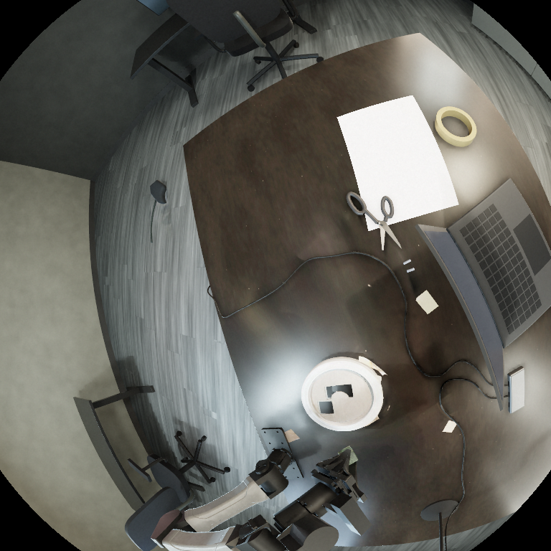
Operator: If you measured straight from the white disc at 367,392 to the spot at 325,529 with a ruler, what would you get?
1. 44.9 in 2. 22.8 in 3. 5.9 in 4. 11.5 in
Robot: 4
Operator: Distance of the spot at 325,529 from the lens?
1. 6.8 in 2. 4.5 in
Robot: 1
Operator: How far from the camera would you say the laptop at 504,270 is?
1. 11.7 in 2. 20.1 in
Robot: 1
Operator: I need the actual distance from the spot at 243,484 to the grey rectangular box at 514,379, not the on-screen one.
1. 2.8 in 2. 5.9 in 3. 12.3 in 4. 25.7 in
Robot: 4
Operator: Which one is farther, camera-wise: the grey rectangular box at 514,379 or the spot at 243,484?
1. the spot at 243,484 2. the grey rectangular box at 514,379
Robot: 1
Operator: Can you tell me whether the white disc at 367,392 or the spot at 150,479 is closer to the camera?
1. the white disc at 367,392 2. the spot at 150,479
Robot: 1
